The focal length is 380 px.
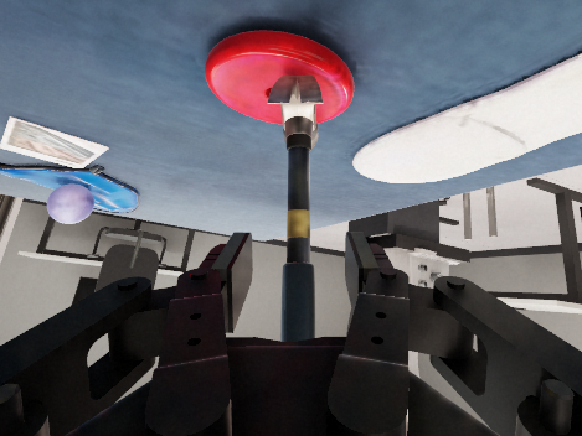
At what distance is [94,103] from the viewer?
32.1 centimetres

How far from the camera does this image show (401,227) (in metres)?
0.750

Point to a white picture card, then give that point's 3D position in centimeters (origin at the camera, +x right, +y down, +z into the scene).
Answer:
(37,138), at (-27.4, -9.8, 42.6)

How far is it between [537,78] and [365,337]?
20.0 centimetres

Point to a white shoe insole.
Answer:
[494, 120]

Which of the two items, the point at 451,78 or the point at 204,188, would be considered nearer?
the point at 451,78

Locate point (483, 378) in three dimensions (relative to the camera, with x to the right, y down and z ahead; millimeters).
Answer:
(51, 39, 103)

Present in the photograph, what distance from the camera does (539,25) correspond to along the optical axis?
15.9cm

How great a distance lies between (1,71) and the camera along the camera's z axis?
0.941 ft

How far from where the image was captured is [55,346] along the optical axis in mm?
90

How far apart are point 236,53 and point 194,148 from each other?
214 millimetres

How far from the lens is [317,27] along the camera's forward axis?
185 millimetres

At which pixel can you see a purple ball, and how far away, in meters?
(61, 202), 0.588 meters

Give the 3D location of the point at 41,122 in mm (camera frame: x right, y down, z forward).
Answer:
(-244, -105, 382)

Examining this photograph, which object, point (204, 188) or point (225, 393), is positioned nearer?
point (225, 393)

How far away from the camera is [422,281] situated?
0.752 metres

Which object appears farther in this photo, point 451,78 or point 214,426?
point 451,78

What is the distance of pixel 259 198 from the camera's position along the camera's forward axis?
1.905ft

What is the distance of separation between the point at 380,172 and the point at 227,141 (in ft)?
0.505

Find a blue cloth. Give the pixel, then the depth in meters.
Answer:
(111, 190), 0.610 meters

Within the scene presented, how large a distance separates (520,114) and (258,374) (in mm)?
239
